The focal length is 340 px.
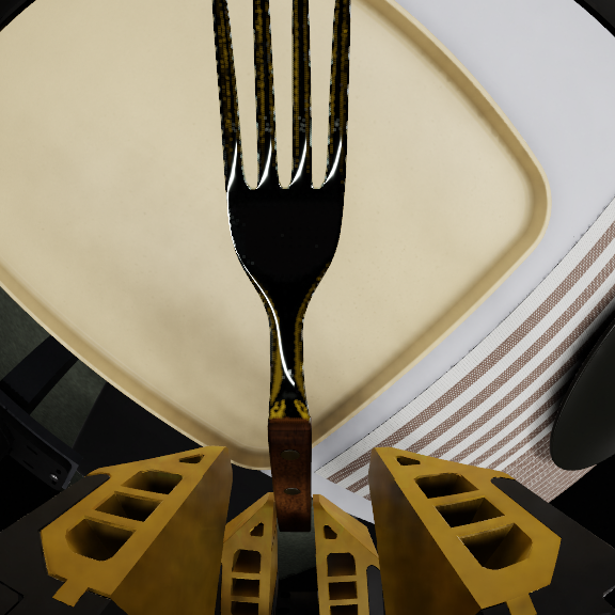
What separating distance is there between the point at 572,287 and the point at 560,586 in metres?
0.22

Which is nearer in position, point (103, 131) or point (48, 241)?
point (103, 131)

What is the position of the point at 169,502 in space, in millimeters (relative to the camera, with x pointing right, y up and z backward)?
(-26, -37, -52)

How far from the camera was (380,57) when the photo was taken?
126 mm

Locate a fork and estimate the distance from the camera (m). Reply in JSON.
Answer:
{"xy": [299, 219], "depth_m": 0.066}

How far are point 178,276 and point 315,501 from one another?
0.425ft

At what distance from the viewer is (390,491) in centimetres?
6.7

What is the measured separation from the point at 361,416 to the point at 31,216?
0.826 feet

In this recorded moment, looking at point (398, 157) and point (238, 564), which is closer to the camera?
point (238, 564)

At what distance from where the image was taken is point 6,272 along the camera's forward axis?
0.530ft

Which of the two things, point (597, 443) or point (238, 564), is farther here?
point (597, 443)

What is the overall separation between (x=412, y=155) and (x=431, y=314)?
3.45 inches

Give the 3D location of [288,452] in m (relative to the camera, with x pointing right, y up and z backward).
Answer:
(-0.006, -0.044, -0.095)

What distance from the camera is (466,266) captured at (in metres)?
0.17

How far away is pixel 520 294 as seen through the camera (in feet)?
0.59

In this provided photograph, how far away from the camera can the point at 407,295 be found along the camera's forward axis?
177mm

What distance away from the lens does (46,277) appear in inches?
6.62

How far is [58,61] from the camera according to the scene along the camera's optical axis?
0.12 metres
